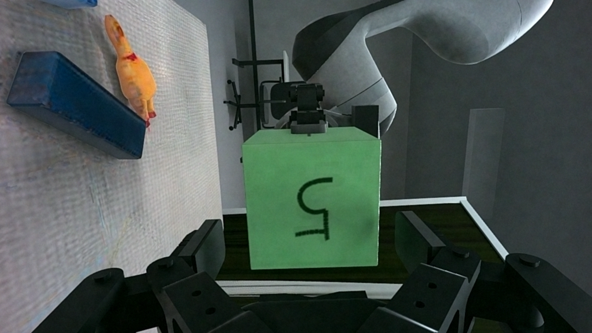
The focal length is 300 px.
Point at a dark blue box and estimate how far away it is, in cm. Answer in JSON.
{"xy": [49, 95], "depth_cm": 26.4}
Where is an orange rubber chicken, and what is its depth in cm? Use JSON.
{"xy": [140, 85], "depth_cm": 41.2}
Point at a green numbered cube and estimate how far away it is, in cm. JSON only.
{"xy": [298, 190], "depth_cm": 15.1}
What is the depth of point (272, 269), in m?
1.151
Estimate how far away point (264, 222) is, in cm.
15.5
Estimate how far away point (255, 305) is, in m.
0.082
